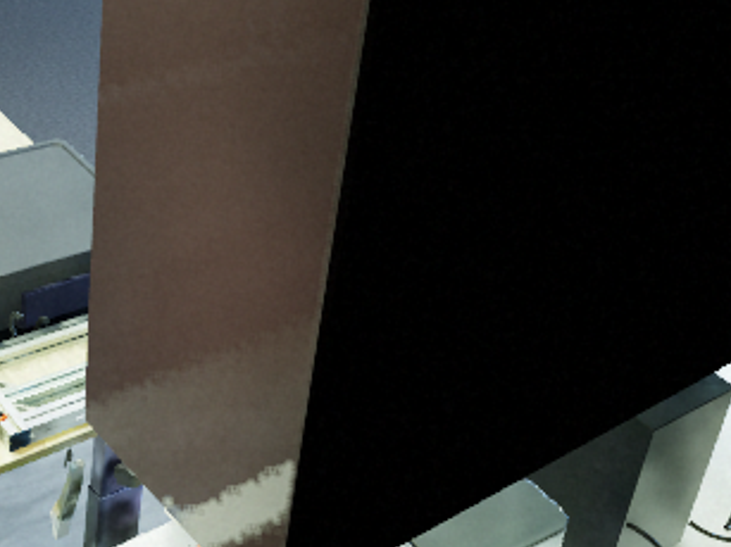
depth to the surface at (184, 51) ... 3.4 feet
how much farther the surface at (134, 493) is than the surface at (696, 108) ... 4.5 feet
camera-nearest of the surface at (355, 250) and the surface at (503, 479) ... the surface at (355, 250)
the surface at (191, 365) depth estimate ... 3.9 feet
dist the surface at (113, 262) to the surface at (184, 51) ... 0.9 feet
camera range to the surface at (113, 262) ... 4.1 feet
